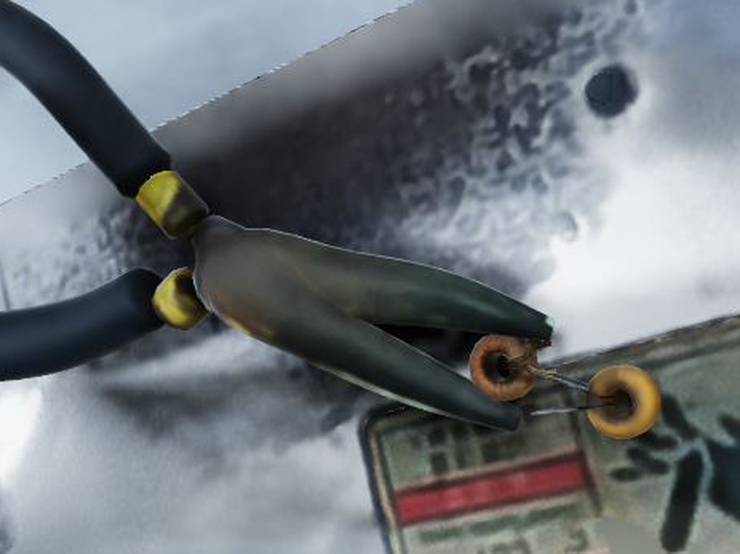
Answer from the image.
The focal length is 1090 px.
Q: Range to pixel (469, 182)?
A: 16.4 centimetres
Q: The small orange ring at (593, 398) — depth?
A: 14.8 centimetres
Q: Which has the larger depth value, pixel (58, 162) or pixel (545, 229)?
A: pixel (58, 162)
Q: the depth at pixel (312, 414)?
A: 17.9 centimetres
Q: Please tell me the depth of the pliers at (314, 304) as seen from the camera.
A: 16.1 centimetres
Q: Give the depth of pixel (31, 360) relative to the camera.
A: 18.1 centimetres
